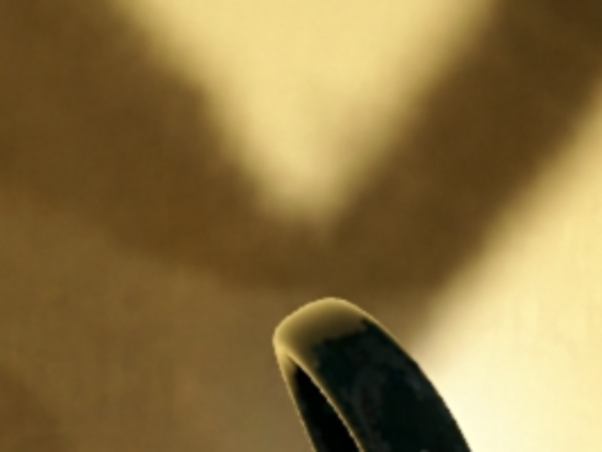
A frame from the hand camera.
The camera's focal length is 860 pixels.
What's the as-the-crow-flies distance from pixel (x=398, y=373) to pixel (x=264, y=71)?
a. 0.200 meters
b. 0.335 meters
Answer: a. 0.200 meters
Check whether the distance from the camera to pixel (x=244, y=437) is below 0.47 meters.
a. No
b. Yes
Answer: b. Yes
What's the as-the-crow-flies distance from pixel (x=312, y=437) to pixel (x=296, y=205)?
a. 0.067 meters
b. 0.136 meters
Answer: b. 0.136 meters
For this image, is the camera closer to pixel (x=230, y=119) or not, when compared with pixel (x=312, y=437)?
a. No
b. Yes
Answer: a. No
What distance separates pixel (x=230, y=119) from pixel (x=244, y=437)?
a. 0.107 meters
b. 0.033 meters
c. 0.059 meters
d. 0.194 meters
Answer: a. 0.107 meters
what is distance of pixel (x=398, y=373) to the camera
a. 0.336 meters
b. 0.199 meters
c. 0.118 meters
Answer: c. 0.118 meters
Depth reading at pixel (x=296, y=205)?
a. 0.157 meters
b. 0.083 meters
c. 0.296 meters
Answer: c. 0.296 meters
